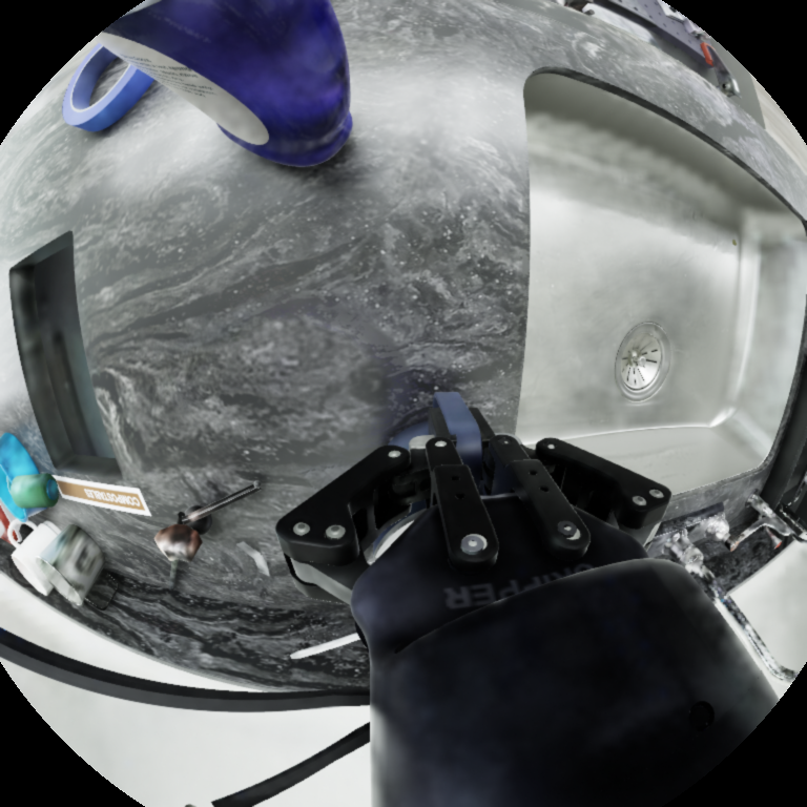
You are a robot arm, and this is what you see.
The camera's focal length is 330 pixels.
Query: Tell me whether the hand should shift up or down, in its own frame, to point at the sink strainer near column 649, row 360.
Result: Down
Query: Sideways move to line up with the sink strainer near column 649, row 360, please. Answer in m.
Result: Right by 0.349 m
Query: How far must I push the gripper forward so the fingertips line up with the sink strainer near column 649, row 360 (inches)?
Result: 8.5 in
